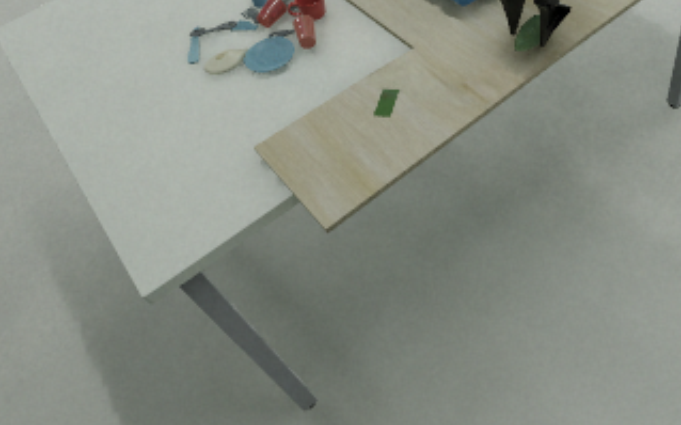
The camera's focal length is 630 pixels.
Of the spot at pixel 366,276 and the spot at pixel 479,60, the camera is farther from the spot at pixel 366,276.
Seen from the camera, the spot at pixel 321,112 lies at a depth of 1.1m.
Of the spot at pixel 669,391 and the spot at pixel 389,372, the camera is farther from the spot at pixel 389,372.
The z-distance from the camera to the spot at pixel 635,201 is 1.7m.
